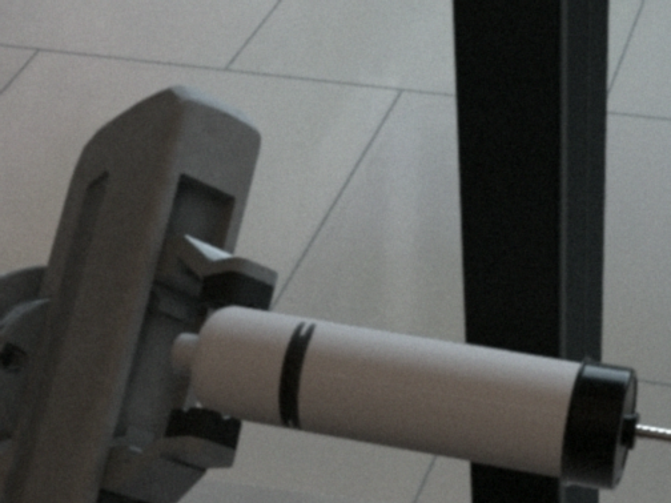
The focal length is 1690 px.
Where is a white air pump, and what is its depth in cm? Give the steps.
Pixel: (541, 397)
Edge pixels: (467, 460), (483, 347)
Span in the image = sqrt((483 - 467)^2 + (460 - 347)^2) = 114 px
Actual span: about 3.4 cm
Distance from the camera = focal length * actual span / span in the image = 1690 * 3.4 / 114 = 50.4 cm
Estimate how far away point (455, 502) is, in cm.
203.3
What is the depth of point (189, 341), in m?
0.53
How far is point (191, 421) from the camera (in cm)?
51.6
